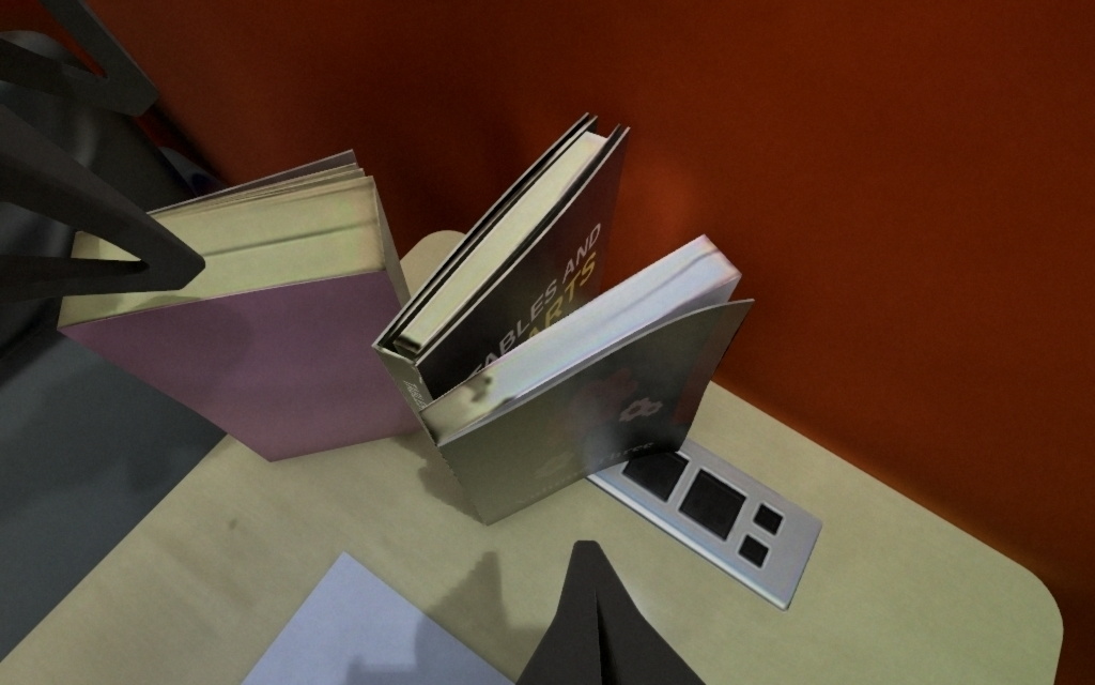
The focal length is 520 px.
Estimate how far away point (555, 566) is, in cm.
34.8
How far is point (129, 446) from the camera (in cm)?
64.5
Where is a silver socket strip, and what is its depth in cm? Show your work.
Pixel: (691, 486)
Edges: (684, 546), (737, 467)
Size in the image = √((737 - 684)² + (546 - 467)²) = 95 px
Physical size ≈ 7.0 cm
Depth = focal length · physical size / size in the image = 520 · 7.0 / 95 = 38.3 cm
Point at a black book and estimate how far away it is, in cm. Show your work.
Pixel: (671, 325)
Edges: (459, 482), (753, 303)
Size in the image = √((753 - 459)² + (482 - 303)²) = 344 px
Physical size ≈ 15.0 cm
Depth = focal length · physical size / size in the image = 520 · 15.0 / 344 = 22.7 cm
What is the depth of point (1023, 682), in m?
0.324
